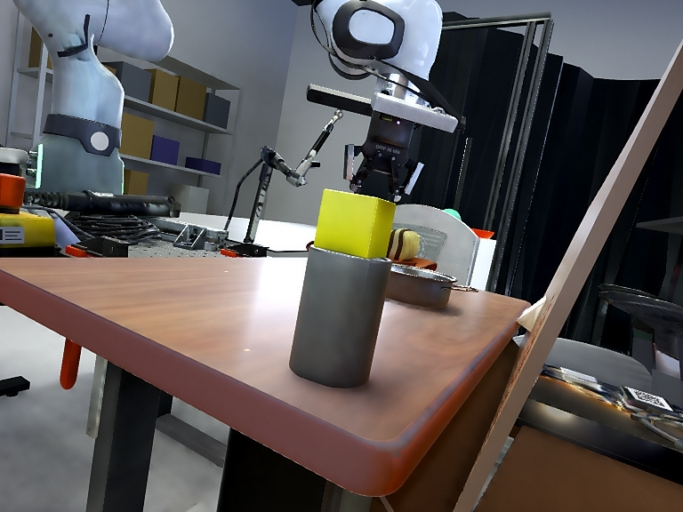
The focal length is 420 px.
does the metal pot at (411, 292) sit closer to the lens than the grey cylinder at (349, 306) does
A: Yes
B: No
B
Based on this photo, what's the distance between the point at (670, 496) and the yellow cube at (340, 217)?
A: 29.4 centimeters
B: 72.3 centimeters
C: 46.1 centimeters
C
So how far away from us is the yellow cube at (340, 217) in this picture?
A: 6.9 centimeters
B: 4.0 centimeters
C: 11.7 centimeters
D: 20.1 centimeters
D
Does the point at (332, 257) lie farther from the camera than the point at (265, 292)?
A: No
B: Yes
A
Compute the depth of the point at (142, 58) in camera coordinates.
A: 52.0 centimeters
B: 33.3 centimeters
C: 21.4 centimeters
D: 81.2 centimeters
D
What's the depth to the point at (477, 473)?
A: 11.7 centimeters
B: 2.8 centimeters
C: 1.3 centimeters
D: 5.7 centimeters
A
